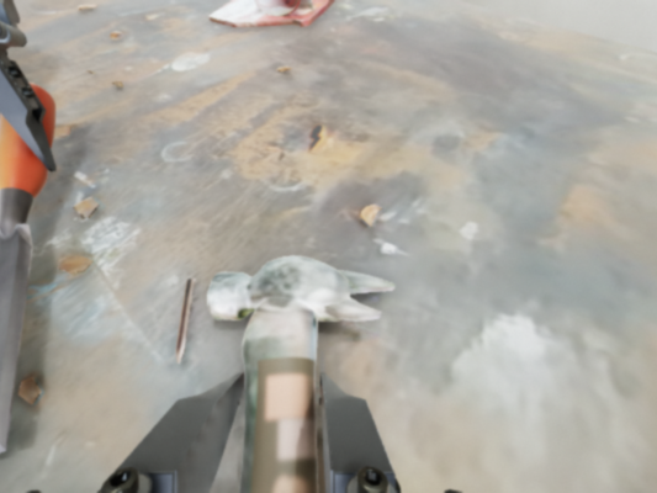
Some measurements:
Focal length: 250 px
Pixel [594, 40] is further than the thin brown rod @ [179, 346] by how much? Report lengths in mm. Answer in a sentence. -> From the camera, pixel [594, 40] is more distant than the thin brown rod @ [179, 346] by 247 millimetres.
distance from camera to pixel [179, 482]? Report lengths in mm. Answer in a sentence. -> Pixel [179, 482] appears at a camera distance of 48 millimetres.
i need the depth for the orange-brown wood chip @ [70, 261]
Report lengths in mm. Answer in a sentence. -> The depth of the orange-brown wood chip @ [70, 261] is 139 millimetres.
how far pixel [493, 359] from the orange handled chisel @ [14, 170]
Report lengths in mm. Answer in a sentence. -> The 3D distance between pixel [493, 359] and the orange handled chisel @ [14, 170] comes to 285 millimetres.
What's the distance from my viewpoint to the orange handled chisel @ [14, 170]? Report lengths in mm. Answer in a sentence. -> The estimated depth of the orange handled chisel @ [14, 170] from the camera is 128 millimetres.
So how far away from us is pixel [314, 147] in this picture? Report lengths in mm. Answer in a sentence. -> Pixel [314, 147] lies at roughly 216 millimetres from the camera.
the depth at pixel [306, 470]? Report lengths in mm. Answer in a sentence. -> The distance between the lens and pixel [306, 470] is 77 millimetres.
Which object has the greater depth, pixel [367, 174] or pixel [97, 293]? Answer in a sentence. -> From the camera's viewpoint, the farther of pixel [367, 174] and pixel [97, 293] is pixel [367, 174].
